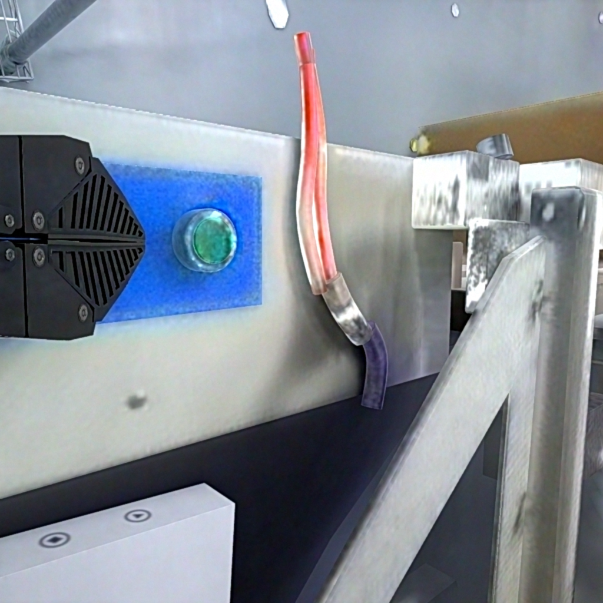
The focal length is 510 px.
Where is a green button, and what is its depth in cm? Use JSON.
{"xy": [212, 240], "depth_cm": 24.3}
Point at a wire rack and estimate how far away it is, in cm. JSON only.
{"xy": [17, 58], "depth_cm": 72.9}
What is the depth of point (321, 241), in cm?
29.7
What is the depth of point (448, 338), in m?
0.412
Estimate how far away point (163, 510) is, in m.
0.240
